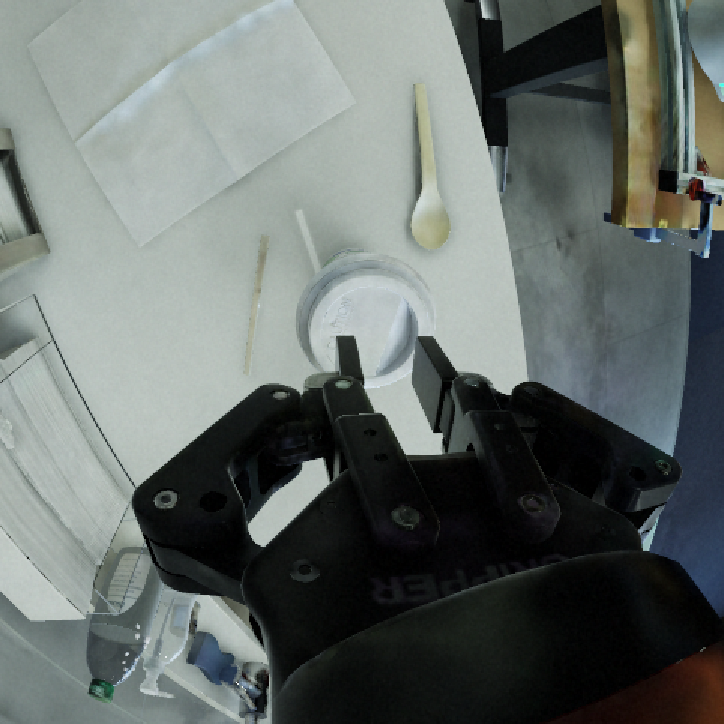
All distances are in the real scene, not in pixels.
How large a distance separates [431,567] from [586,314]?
1.543m

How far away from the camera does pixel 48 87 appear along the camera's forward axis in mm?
263

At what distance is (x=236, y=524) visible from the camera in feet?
0.251

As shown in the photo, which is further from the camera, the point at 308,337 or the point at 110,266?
the point at 110,266

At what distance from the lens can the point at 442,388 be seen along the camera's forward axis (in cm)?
13.8

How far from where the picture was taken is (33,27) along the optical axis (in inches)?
9.16

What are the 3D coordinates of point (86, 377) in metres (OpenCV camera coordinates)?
(-0.292, 0.020, 0.394)

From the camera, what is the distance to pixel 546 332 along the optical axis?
1.397 metres

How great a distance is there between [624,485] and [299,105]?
1.130ft

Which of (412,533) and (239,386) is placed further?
(239,386)

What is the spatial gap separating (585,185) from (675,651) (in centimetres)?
147.1

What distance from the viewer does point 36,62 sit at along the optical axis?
249 millimetres

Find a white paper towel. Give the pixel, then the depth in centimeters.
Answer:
(143, 83), 27.7 centimeters

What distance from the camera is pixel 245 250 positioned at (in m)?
0.358

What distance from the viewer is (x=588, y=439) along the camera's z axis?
0.353ft

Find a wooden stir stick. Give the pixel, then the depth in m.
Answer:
[254, 316], 0.383 m

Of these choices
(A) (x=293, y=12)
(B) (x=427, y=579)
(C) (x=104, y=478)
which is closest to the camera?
(B) (x=427, y=579)

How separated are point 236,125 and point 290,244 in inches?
4.49

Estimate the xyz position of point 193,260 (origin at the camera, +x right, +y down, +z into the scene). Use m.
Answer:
(-0.151, -0.089, 0.357)
